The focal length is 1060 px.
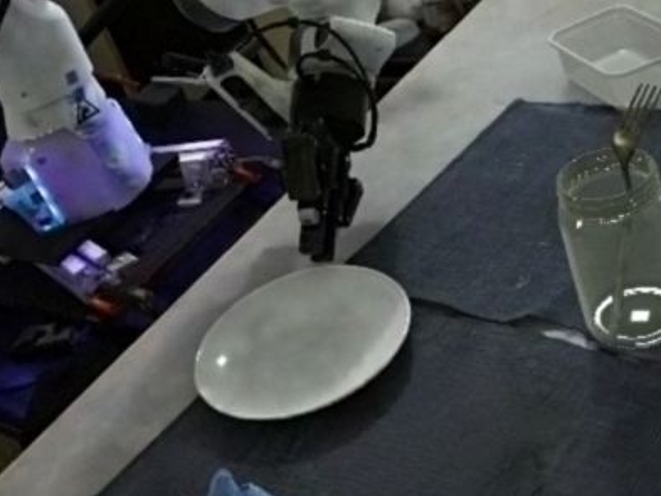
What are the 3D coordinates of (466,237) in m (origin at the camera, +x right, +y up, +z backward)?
(0.127, 0.010, -1.001)

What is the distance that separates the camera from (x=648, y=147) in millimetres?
1028

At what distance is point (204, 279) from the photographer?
43.20 inches

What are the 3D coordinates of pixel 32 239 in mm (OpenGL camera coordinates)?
(-342, 10, -1210)

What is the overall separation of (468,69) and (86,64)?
45.8 cm

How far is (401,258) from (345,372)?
0.533ft

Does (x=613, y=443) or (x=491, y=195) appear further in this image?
(x=491, y=195)

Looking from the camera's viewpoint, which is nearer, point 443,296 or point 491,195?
point 443,296

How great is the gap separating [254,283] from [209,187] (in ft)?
0.822

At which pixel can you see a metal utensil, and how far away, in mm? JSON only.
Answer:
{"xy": [624, 142], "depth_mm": 775}

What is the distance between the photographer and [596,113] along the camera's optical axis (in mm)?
1110

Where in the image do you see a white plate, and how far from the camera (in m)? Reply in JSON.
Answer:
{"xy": [342, 318], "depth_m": 0.949}

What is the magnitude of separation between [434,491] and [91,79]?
65.4 cm

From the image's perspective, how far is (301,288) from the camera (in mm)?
991

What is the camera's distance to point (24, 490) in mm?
912

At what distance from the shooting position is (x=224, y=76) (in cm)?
100.6

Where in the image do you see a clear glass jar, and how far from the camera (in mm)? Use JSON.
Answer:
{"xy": [616, 276], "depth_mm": 770}

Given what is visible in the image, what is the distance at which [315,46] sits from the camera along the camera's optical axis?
0.991 metres

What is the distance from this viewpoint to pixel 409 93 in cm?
129.7

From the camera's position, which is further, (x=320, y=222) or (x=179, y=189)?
(x=179, y=189)
